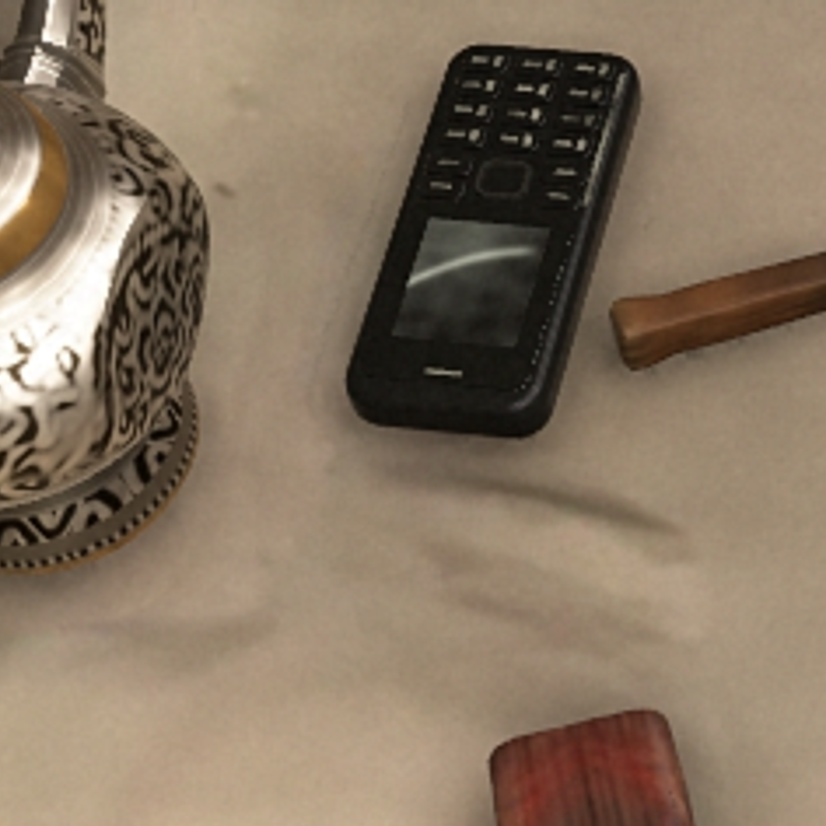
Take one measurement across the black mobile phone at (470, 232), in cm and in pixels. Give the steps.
Actual size ~ 5.0 cm
Edges: (399, 212), (594, 268)
Size in the image = sqrt((594 - 399)**2 + (268 - 212)**2) = 203 px
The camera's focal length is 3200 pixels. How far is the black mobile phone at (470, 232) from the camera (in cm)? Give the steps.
Depth = focal length * actual size / size in the image = 3200 * 5.0 / 203 = 78.8 cm
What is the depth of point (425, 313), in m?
0.75
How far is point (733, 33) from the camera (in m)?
0.81
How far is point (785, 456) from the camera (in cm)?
73.6
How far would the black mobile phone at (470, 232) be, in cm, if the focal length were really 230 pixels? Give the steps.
Depth = focal length * actual size / size in the image = 230 * 5.0 / 203 = 5.7 cm
